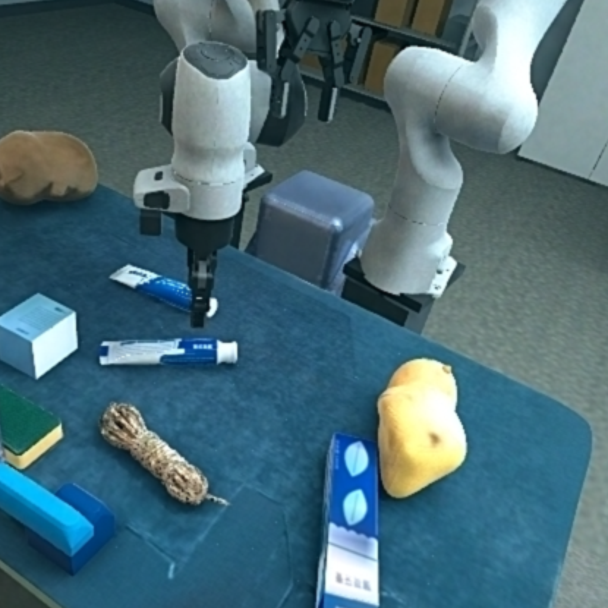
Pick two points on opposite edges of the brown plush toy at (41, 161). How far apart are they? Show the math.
Real size ≈ 13.3 cm
Opposite edges: (41, 131), (41, 200)
Apparent size = 200 - 131 = 69 px
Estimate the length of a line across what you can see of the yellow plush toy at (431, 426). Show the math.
Real size ≈ 10.3 cm
Opposite edges: (378, 430), (461, 424)
Apparent size = √((461 - 378)² + (430 - 424)²) = 83 px
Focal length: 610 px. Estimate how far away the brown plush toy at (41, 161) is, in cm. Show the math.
Distance = focal length · real size / apparent size = 610 · 13.3 / 69 = 117.6 cm
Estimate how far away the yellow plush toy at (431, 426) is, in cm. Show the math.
Distance = focal length · real size / apparent size = 610 · 10.3 / 83 = 75.7 cm
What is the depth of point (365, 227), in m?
1.420
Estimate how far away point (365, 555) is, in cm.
66.1
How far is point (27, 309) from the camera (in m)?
0.848
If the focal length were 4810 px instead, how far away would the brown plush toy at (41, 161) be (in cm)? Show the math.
Distance = focal length · real size / apparent size = 4810 · 13.3 / 69 = 927.1 cm
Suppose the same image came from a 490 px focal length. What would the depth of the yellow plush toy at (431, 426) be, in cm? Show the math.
Distance = focal length · real size / apparent size = 490 · 10.3 / 83 = 60.8 cm
